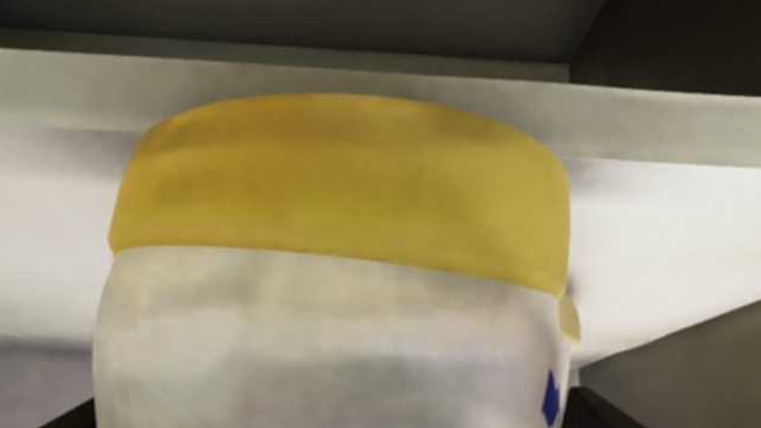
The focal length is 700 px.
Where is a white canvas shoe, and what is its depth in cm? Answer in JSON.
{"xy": [257, 393], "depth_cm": 7.2}
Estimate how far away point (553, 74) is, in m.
0.46
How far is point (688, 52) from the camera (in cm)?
29.5
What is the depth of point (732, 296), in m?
0.23
